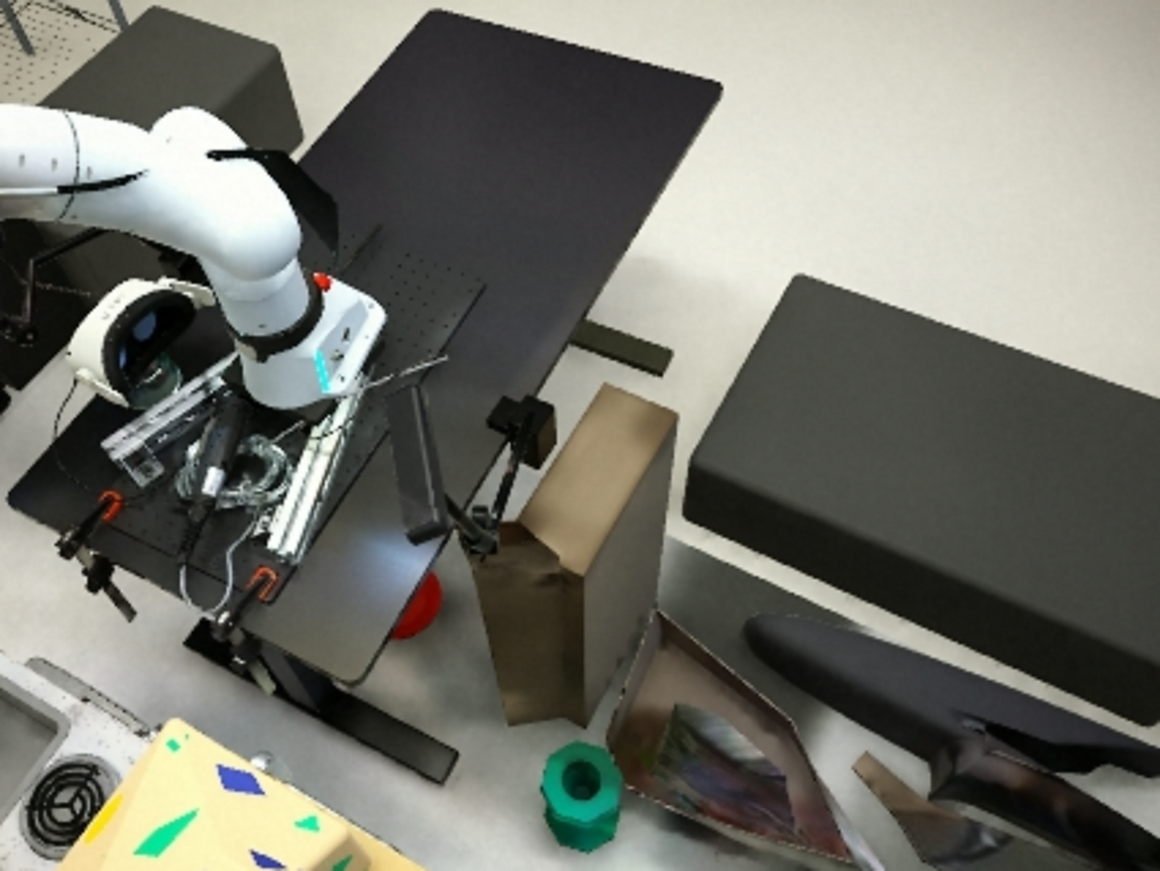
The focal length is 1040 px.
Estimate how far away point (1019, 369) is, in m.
2.006
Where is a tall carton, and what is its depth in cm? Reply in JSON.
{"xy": [547, 648], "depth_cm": 164.1}
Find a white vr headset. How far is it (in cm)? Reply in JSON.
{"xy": [148, 315], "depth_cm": 150.3}
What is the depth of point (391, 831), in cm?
186.3
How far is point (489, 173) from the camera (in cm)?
175.1
